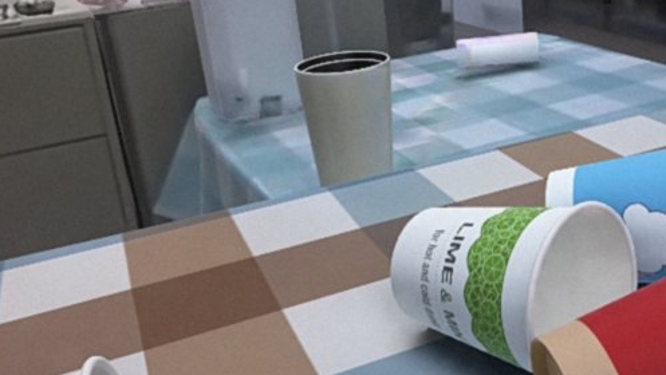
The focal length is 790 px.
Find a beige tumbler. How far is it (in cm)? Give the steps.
Location: (345, 141)
Endpoints: (307, 124), (391, 106)
Span in pixels = √((391 − 307)² + (124 − 106)²) = 86 px
Physical span ≈ 7.1 cm
Distance from the camera = focal length × physical span ÷ span in pixels = 790 × 7.1 ÷ 86 = 65.2 cm
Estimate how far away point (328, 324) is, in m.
0.361
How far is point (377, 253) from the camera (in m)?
0.425
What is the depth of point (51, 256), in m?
0.458
